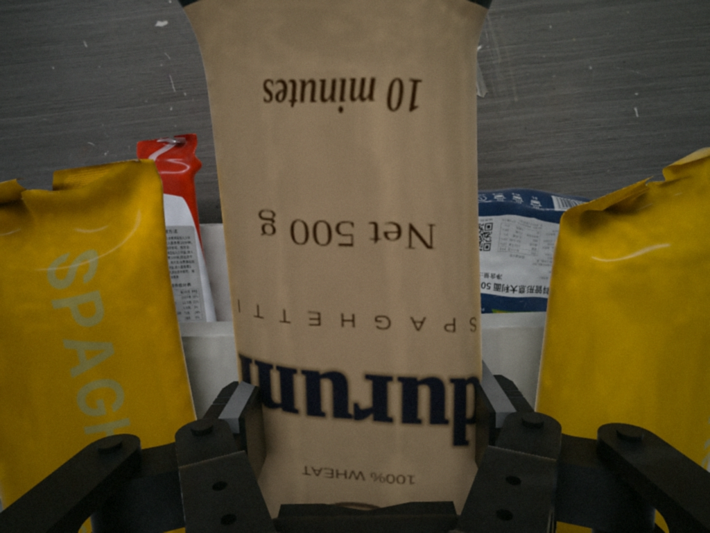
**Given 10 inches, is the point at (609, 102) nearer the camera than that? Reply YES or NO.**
NO.

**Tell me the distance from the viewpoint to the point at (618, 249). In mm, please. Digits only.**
135

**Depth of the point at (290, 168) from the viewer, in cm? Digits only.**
11.3

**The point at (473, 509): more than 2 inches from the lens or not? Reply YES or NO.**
YES.

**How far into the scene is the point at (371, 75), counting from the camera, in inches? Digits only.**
4.1

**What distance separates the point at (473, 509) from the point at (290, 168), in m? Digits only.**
0.080

